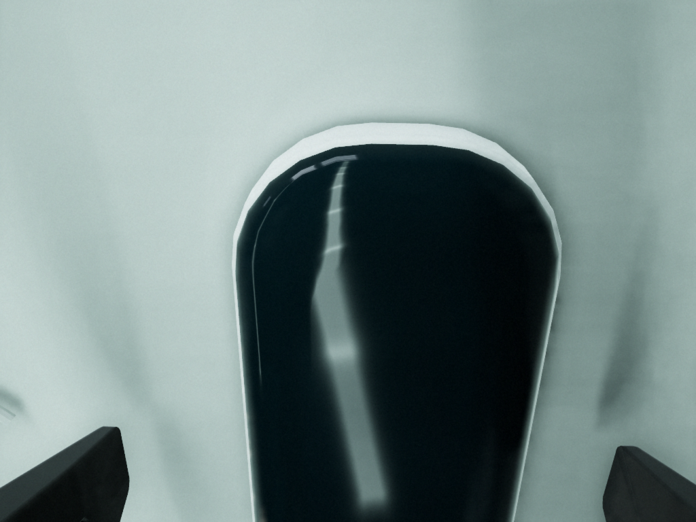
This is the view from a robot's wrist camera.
The point at (111, 406) lies roughly 0.051m from the fingertips.
To line up with the point at (146, 88), the gripper must shift left.
For the fingers to line up with the point at (106, 258), the hand should shift 0.044m to the left.
In the wrist camera frame, the gripper points at the point at (106, 258) by going up.
Depth-wise, along the approach, the point at (146, 88) lies in front of the fingers by 0.012m.
Along the tool axis, the point at (106, 258) sits beyond the tool tip by 0.012m.
